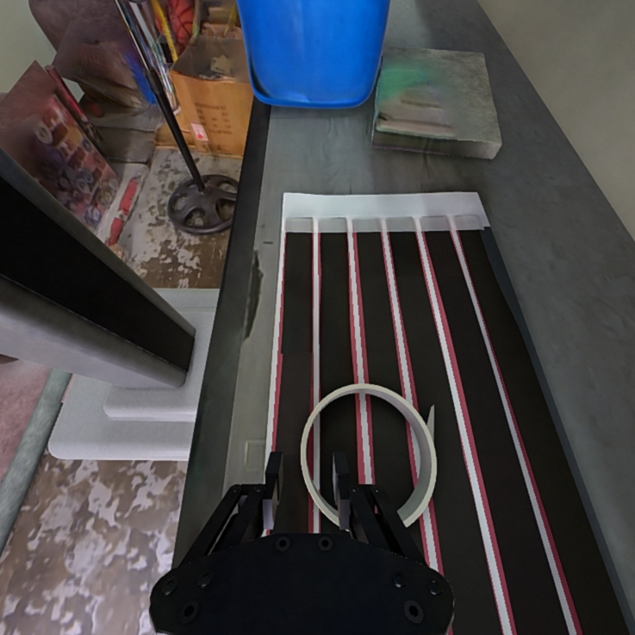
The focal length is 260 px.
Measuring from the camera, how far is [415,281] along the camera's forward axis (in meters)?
0.241

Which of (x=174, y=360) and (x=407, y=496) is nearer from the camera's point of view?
(x=407, y=496)

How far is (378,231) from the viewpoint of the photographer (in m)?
0.266

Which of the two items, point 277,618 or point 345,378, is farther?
point 345,378

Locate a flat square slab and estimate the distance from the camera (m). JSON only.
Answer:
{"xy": [445, 115], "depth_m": 0.329}

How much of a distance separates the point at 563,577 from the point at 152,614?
0.220m

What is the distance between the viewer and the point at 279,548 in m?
0.090

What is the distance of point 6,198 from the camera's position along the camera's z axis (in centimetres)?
27.1

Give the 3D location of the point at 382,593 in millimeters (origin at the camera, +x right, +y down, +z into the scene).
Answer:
(20, 82, 77)

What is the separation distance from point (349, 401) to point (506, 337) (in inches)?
5.58

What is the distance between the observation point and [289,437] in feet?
0.605

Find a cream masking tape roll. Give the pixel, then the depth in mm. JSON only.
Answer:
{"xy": [430, 474], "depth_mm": 158}

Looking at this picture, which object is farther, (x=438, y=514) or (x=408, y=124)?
(x=408, y=124)

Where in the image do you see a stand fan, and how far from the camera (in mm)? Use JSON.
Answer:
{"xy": [195, 187], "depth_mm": 1386}

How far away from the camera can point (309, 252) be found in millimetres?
254

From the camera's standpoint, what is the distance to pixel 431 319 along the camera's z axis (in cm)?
22.4

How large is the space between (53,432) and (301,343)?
32.38 inches

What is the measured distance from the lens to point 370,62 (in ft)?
1.025

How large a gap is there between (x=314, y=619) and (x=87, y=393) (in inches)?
34.20

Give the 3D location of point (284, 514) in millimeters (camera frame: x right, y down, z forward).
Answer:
(-21, 126, 165)
